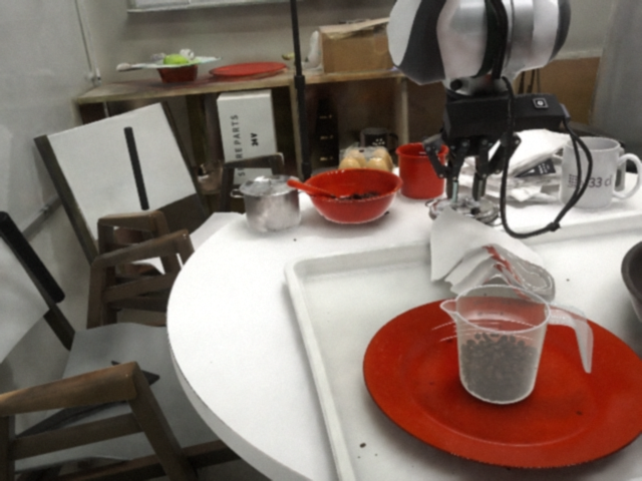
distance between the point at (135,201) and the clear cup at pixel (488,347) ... 145 cm
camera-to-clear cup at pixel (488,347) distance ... 51 cm
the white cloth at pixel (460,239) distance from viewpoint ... 75 cm
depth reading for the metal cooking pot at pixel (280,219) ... 94 cm
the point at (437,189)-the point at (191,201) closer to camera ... the point at (437,189)
